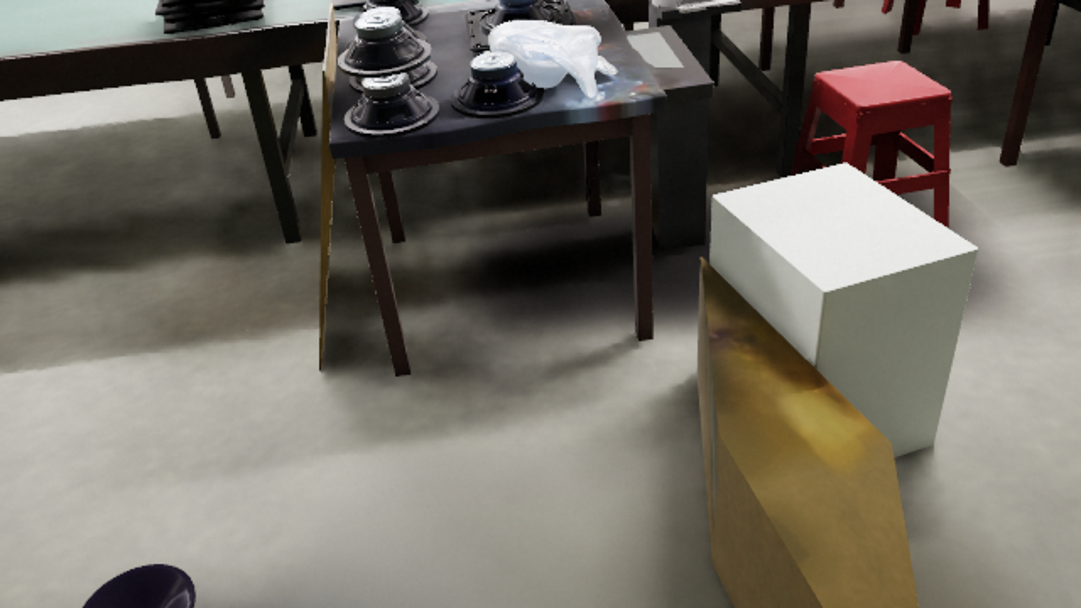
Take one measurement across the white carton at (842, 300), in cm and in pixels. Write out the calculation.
Actual size ≈ 38.3 cm
Edges: (794, 347), (930, 217)
Size in the image = √((930 − 794)² + (347 − 217)²) = 188 px
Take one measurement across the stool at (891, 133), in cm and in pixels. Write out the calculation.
Actual size ≈ 42.0 cm
Edges: (807, 106), (949, 153)
Size in the image = √((949 − 807)² + (153 − 106)²) = 150 px
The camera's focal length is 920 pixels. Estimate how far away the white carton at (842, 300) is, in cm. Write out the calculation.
Distance from the camera = focal length × actual size ÷ size in the image = 920 × 38.3 ÷ 188 = 187.4 cm
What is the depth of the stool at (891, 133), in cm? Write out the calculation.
Distance from the camera = focal length × actual size ÷ size in the image = 920 × 42.0 ÷ 150 = 257.6 cm
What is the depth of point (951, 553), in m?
1.78
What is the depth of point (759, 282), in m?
1.88
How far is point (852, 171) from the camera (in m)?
2.04
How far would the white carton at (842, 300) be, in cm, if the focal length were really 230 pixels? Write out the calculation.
Distance from the camera = focal length × actual size ÷ size in the image = 230 × 38.3 ÷ 188 = 46.9 cm
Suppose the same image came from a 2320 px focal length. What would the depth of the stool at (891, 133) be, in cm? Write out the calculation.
Distance from the camera = focal length × actual size ÷ size in the image = 2320 × 42.0 ÷ 150 = 649.6 cm
